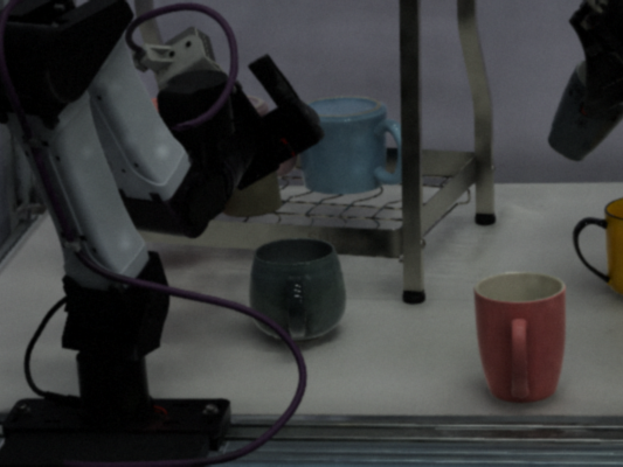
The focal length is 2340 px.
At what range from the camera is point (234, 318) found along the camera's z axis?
94.44 inches

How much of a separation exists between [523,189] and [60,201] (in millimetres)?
886

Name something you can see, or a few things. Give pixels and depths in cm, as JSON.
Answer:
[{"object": "dark grey green cup", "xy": [306, 300], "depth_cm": 228.1}, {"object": "pink cup", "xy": [517, 327], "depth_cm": 207.3}, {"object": "silver dish rack", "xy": [375, 239], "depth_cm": 239.9}]

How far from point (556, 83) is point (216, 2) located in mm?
417

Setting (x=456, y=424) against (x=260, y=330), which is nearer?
(x=456, y=424)

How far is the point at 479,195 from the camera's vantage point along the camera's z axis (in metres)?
2.635

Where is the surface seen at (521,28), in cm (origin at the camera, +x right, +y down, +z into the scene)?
(24.8, -24.2, 276.1)

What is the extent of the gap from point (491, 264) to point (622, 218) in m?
0.204

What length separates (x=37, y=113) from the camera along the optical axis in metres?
1.937

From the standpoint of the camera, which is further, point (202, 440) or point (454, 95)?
point (454, 95)

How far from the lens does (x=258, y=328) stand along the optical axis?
2.365 m

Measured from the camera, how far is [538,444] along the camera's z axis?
206.4 cm

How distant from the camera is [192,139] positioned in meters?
2.141

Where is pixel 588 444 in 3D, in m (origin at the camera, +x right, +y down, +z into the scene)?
(0.243, 0.185, 2.058)

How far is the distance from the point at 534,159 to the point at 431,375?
651 millimetres

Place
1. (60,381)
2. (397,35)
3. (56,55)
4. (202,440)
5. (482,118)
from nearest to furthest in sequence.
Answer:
(56,55) < (202,440) < (60,381) < (482,118) < (397,35)

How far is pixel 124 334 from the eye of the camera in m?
2.088

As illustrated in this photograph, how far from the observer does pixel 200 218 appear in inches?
83.82
